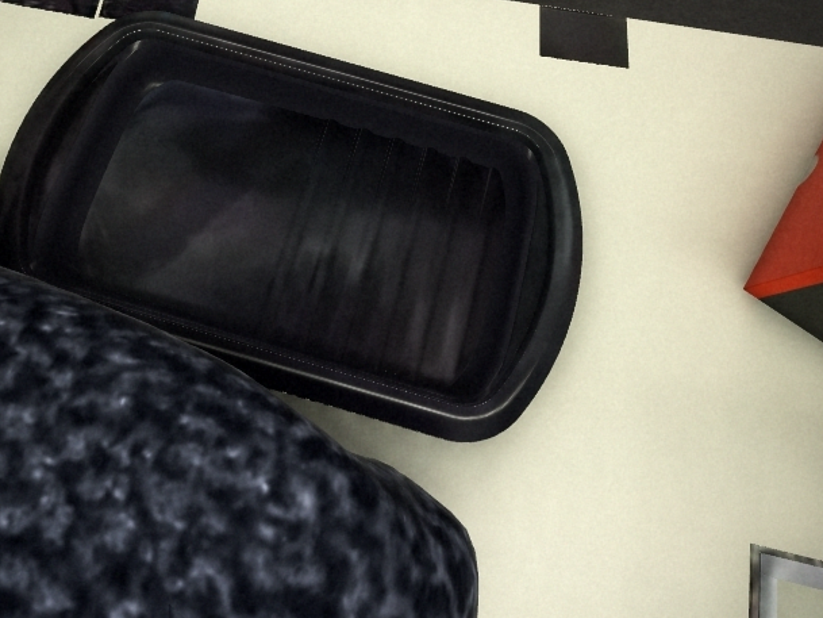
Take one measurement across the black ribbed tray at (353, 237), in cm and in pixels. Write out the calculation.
Real size ≈ 25.3 cm
Edge pixels: (13, 138), (575, 302)
Size in the image = √((575 - 13)² + (302 - 138)²) = 585 px
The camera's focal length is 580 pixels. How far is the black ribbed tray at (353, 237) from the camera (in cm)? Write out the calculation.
Distance = focal length × real size / size in the image = 580 × 25.3 / 585 = 25.1 cm
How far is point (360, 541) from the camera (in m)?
0.145
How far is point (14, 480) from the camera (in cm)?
13.3
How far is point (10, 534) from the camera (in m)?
0.129
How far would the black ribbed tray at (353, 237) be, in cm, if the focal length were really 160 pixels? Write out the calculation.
Distance = focal length × real size / size in the image = 160 × 25.3 / 585 = 6.9 cm
